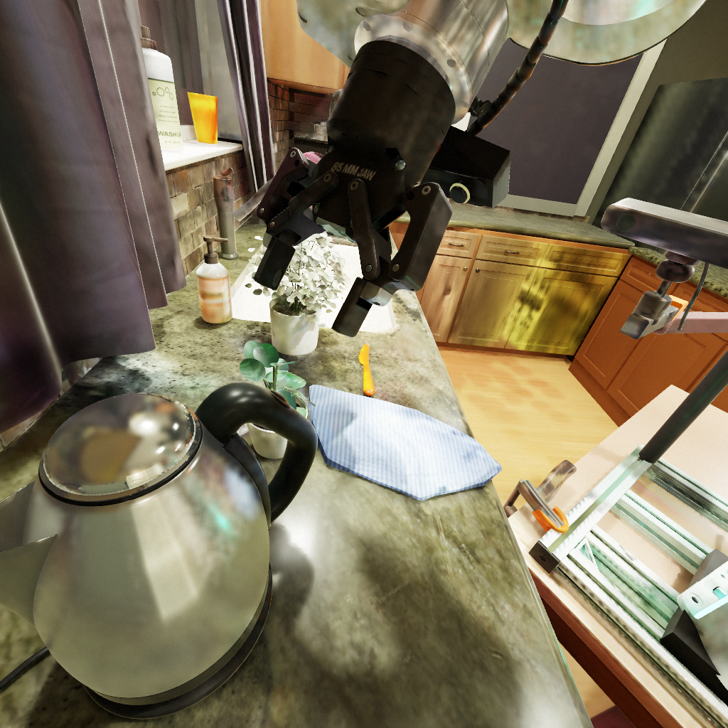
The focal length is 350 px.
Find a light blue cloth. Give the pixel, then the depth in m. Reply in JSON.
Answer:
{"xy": [395, 432], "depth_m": 0.521}

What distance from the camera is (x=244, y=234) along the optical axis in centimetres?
128.1

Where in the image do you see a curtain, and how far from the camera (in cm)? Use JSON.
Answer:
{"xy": [247, 46], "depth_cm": 100.4}

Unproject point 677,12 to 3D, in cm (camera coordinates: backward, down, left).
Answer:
(-18.7, -18.9, -16.8)

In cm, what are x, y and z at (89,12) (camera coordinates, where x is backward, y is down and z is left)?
(-42.2, -42.6, 33.2)

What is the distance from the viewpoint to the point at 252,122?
3.954 ft

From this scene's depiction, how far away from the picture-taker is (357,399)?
1.899ft

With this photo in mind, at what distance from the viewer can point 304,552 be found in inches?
15.04

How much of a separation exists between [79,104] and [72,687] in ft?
1.809

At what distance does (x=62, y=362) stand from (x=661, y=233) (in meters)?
0.764

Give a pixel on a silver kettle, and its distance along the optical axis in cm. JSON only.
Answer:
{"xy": [183, 552], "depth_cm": 20.1}

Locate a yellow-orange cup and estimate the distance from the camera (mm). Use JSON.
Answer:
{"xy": [204, 127], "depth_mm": 1063}

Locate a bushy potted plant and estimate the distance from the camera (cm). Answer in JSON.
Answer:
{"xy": [289, 321], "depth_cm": 63.5}

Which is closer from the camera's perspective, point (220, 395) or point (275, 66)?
point (220, 395)

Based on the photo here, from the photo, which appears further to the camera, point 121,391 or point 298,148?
point 298,148

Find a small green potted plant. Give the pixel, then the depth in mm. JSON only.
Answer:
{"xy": [276, 372], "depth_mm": 401}

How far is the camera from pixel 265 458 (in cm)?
47.8

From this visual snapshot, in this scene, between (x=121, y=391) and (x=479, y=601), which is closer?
(x=479, y=601)

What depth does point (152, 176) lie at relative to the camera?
0.600 meters

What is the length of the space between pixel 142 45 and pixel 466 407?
1963mm

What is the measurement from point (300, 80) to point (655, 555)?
1970mm

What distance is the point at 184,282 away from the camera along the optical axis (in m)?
0.747

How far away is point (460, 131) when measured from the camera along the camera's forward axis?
0.259 meters
